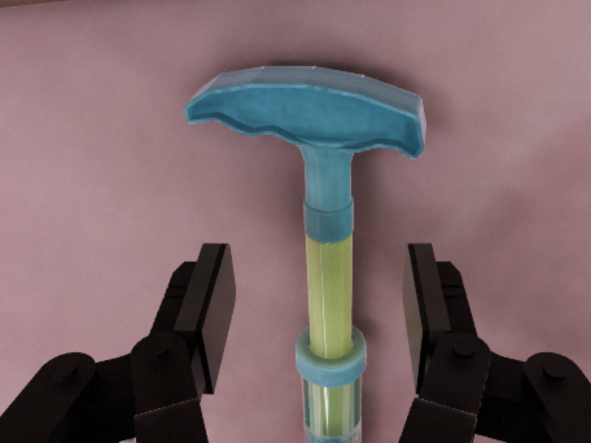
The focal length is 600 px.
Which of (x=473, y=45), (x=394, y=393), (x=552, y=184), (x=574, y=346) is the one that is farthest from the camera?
(x=394, y=393)

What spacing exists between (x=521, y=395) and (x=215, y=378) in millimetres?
75

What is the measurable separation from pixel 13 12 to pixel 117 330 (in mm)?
138

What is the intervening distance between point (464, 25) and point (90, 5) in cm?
11.8

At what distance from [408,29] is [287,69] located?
0.135 ft

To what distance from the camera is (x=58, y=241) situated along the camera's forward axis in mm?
250

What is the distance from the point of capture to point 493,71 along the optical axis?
19.7cm

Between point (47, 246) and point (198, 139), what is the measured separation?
83mm

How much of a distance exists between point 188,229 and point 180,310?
99 mm

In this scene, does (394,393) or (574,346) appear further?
(394,393)

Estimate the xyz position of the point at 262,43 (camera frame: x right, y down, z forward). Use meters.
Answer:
(-0.010, -0.058, 0.199)

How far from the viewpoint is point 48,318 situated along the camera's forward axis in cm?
27.3

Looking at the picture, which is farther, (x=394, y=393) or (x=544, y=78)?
(x=394, y=393)

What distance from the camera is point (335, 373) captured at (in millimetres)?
237

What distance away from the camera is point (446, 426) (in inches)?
4.20

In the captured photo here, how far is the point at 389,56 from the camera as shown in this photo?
198 millimetres

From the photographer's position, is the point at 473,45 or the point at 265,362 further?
the point at 265,362

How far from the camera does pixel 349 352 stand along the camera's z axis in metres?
0.241

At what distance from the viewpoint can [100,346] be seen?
11.06 inches

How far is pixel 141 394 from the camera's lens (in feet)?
0.405

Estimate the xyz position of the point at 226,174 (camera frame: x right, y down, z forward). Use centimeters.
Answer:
(-2.5, -1.7, 22.7)

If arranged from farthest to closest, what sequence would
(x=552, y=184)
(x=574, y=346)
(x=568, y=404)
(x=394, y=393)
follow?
(x=394, y=393)
(x=574, y=346)
(x=552, y=184)
(x=568, y=404)

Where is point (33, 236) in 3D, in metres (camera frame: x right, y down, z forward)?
(-0.104, 0.006, 0.249)
